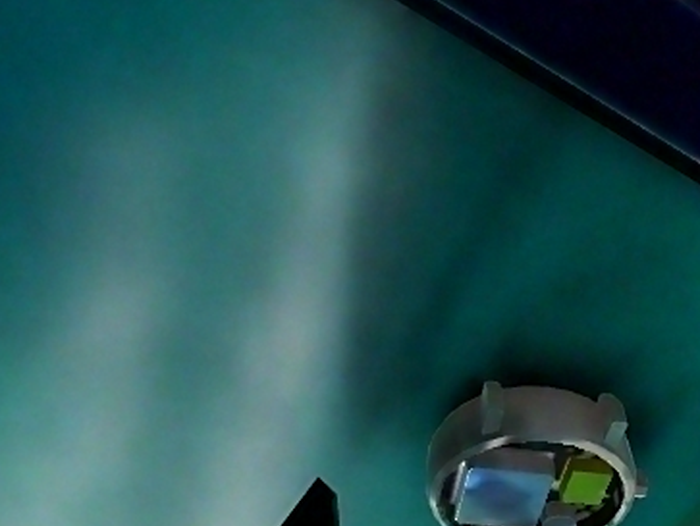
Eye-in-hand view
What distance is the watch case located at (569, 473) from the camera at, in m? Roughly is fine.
Approximately 0.09 meters
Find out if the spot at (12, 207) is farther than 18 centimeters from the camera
No
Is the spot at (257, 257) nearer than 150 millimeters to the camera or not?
Yes
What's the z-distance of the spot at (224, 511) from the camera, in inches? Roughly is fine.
Approximately 5 inches
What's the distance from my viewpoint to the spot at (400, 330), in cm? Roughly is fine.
Approximately 9 centimeters
